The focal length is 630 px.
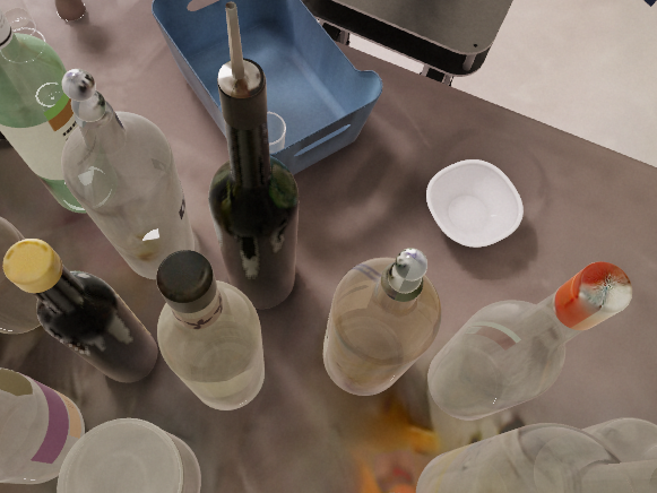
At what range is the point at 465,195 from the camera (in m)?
0.726

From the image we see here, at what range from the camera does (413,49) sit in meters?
1.568

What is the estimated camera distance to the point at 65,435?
1.796ft

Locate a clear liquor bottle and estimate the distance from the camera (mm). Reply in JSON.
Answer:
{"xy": [119, 161], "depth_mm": 473}

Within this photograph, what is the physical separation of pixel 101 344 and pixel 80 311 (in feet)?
0.149

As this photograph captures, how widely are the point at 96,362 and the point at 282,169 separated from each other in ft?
0.759

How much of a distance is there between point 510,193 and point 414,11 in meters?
0.946

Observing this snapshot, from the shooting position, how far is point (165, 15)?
706 mm

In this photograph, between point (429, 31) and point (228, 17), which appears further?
point (429, 31)

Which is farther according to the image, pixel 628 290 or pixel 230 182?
pixel 230 182

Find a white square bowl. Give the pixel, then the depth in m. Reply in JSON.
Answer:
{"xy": [469, 206], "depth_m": 0.722}

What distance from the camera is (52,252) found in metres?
0.392

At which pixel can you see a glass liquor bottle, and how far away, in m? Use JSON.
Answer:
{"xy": [368, 359], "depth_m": 0.478}

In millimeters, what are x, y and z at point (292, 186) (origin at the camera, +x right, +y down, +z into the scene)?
(-28, -46, 481)

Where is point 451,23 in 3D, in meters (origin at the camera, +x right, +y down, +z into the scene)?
(0.293, -0.532, 1.501)

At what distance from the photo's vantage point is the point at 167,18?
712 mm

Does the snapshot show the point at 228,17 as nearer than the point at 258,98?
Yes

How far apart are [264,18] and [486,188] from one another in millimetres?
350

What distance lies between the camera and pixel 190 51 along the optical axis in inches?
30.24

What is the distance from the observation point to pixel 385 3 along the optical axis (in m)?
1.510
